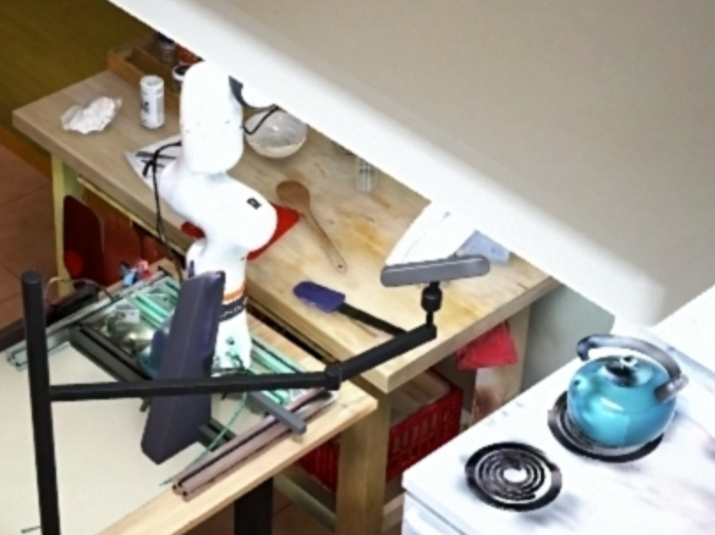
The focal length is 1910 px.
**Question:** Range to the blue kettle seen at (x=597, y=421), in centimetres? Just the number.
**Answer:** 346

**Question:** How far is the crumpled tissue seen at (x=83, y=117) from where the picture was taken, in centimetres? Just the number.
**Answer:** 423

**Question:** Tell me how much more distant the white shaker canister seen at (x=150, y=94) is than the point at (x=189, y=127). (in centimetres) Just the number.
**Answer:** 87

**Question:** The point at (x=675, y=454) — depth, in centimetres? Just the number.
**Answer:** 350

